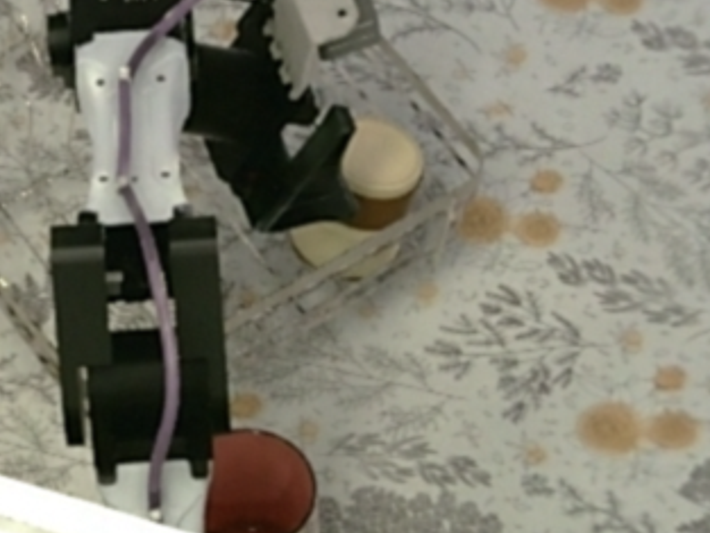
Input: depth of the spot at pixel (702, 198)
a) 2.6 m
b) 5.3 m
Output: a
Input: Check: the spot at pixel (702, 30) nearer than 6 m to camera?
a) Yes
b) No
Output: a
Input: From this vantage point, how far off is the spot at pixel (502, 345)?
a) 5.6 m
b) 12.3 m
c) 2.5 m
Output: c
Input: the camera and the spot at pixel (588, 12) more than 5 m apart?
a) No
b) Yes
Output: a
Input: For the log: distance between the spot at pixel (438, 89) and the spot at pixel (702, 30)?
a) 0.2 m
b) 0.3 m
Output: a
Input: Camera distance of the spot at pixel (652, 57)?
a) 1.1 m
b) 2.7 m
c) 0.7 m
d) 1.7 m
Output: b
